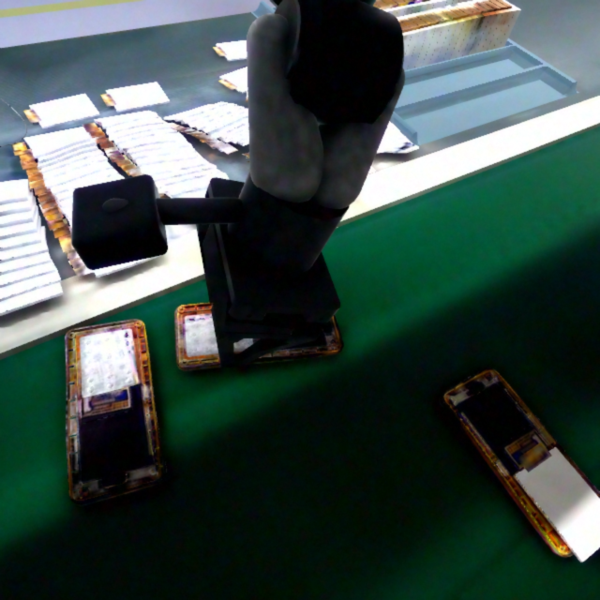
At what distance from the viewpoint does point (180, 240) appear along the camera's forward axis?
1.339 feet

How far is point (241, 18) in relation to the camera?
0.67 metres

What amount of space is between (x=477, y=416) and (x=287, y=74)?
0.26 m

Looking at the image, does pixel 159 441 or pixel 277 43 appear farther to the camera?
pixel 159 441

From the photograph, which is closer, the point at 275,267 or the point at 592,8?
the point at 275,267

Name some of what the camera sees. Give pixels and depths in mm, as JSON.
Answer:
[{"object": "orange phone case", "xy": [120, 400], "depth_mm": 314}, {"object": "blue-grey tray", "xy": [444, 112], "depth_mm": 581}]

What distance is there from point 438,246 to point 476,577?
0.902 feet

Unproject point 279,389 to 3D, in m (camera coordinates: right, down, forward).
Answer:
(-0.015, 0.065, 0.343)

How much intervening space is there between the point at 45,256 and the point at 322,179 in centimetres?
24.4

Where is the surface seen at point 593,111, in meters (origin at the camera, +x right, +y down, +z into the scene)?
(0.391, -0.251, 0.633)

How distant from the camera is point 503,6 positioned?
2.105 ft

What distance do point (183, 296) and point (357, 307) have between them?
0.14 meters

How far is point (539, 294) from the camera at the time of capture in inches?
16.92

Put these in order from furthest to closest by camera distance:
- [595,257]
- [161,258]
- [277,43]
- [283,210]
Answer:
[595,257]
[161,258]
[283,210]
[277,43]

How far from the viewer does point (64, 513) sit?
27.9 cm

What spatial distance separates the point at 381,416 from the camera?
1.115 ft

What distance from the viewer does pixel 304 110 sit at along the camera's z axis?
0.733 ft

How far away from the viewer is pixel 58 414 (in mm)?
313
